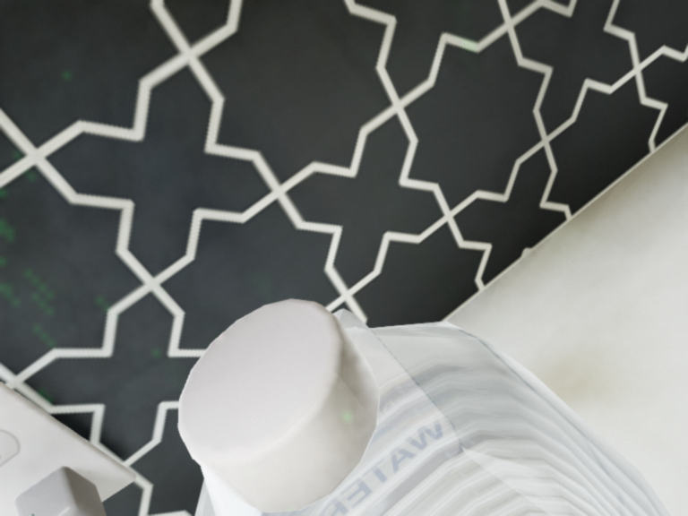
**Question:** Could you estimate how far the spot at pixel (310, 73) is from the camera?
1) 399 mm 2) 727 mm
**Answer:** 1

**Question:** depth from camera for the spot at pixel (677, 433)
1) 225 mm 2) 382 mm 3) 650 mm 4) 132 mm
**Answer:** 2

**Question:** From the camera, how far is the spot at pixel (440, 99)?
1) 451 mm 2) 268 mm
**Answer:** 1

